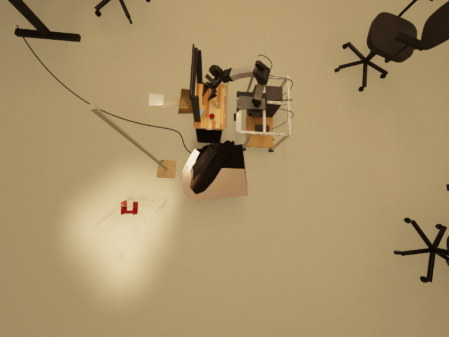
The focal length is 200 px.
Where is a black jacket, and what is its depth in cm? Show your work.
Position in the image: (201, 172)
Edges: (192, 190), (220, 142)
Size in the image = √((220 - 192)² + (190 - 142)²) = 56 px
Actual size ≈ 43.9 cm
Depth = focal length · actual size / size in the image = 200 · 43.9 / 56 = 156.8 cm
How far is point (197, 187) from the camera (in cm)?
149.5
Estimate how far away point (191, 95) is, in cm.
119.7
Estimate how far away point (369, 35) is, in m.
1.955
